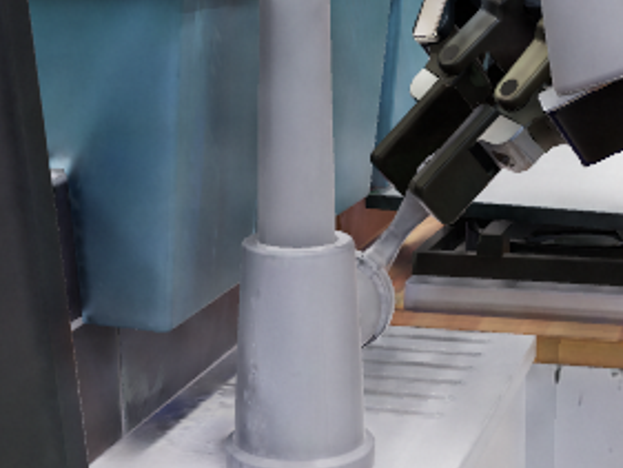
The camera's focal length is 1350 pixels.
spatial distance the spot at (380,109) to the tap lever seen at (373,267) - 21.8 centimeters.
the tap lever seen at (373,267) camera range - 45.3 centimeters.
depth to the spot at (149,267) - 41.9 centimeters.
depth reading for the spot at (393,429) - 47.0 centimeters.
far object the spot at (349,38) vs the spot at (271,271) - The spot at (349,38).
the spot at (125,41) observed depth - 40.0 centimeters.
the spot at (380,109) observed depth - 65.9 centimeters.
